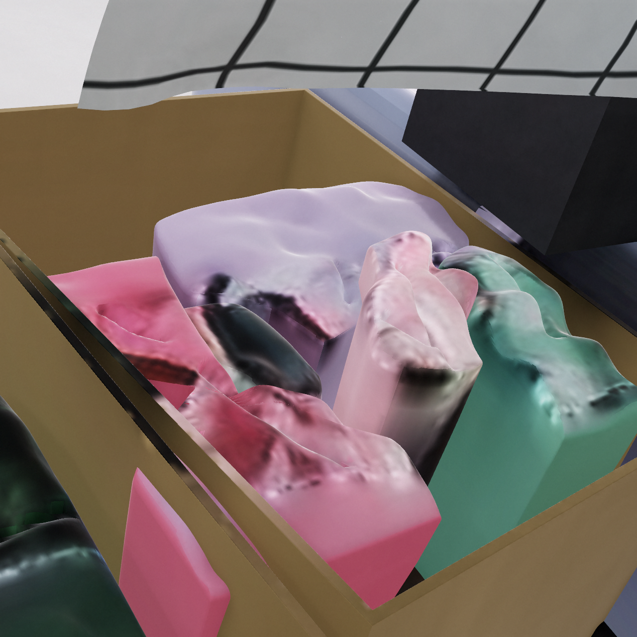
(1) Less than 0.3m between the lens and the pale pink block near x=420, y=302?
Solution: no
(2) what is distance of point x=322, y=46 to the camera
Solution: about 0.264m
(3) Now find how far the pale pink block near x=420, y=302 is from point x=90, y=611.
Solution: about 0.221m
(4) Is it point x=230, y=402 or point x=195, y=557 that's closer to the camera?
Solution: point x=195, y=557
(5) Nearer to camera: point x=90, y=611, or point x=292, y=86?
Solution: point x=292, y=86
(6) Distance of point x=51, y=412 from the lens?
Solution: about 0.448m
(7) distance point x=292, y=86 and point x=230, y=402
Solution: about 0.189m
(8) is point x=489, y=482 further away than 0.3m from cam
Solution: yes
